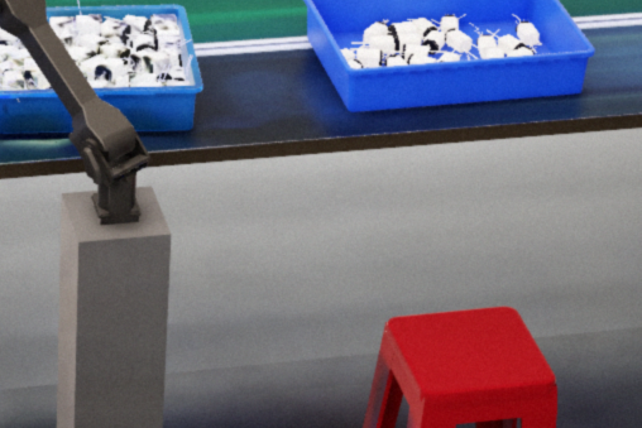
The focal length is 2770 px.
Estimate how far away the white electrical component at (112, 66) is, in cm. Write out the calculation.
Actual size ~ 5.2 cm
Edge pixels: (96, 78), (123, 60)
Size in pixels = sqrt((123 - 96)**2 + (78 - 60)**2) = 32 px
Depth = focal length * actual size / size in pixels = 2770 * 5.2 / 32 = 450.1 cm
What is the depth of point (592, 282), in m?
5.377
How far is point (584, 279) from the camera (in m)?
5.384
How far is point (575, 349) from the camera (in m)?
5.176
